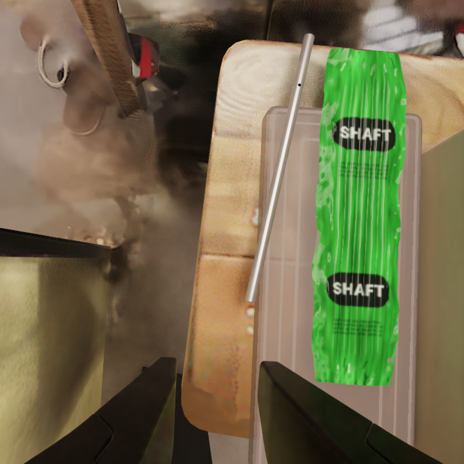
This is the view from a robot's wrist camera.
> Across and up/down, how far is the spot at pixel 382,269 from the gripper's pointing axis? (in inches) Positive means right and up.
(5.4, -1.3)
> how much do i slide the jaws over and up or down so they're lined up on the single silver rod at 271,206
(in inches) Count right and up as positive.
(2.2, 0.5)
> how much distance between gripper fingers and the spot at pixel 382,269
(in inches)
9.9
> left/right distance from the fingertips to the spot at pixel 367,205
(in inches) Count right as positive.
5.0
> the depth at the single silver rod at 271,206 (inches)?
12.6
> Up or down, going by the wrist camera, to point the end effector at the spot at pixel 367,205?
up
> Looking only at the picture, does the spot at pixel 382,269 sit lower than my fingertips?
no
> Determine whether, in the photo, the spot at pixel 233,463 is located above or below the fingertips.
below
